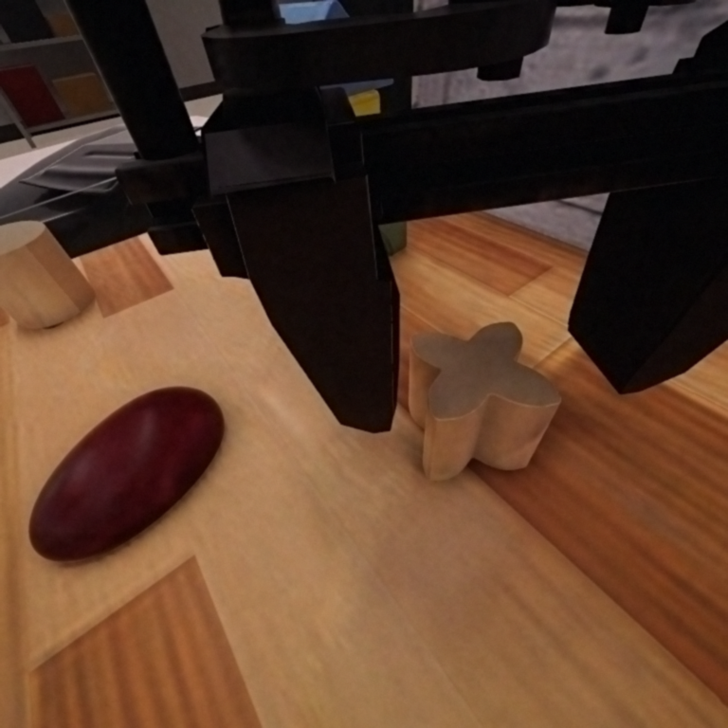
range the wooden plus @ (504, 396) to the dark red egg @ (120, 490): 0.083 meters
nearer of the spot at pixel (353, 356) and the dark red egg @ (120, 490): the spot at pixel (353, 356)
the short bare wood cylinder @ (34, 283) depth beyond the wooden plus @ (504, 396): 0.060 meters
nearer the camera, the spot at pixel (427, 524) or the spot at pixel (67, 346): the spot at pixel (427, 524)
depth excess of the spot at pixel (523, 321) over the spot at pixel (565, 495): 0.039 meters
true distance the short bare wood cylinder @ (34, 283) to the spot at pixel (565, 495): 0.179 meters
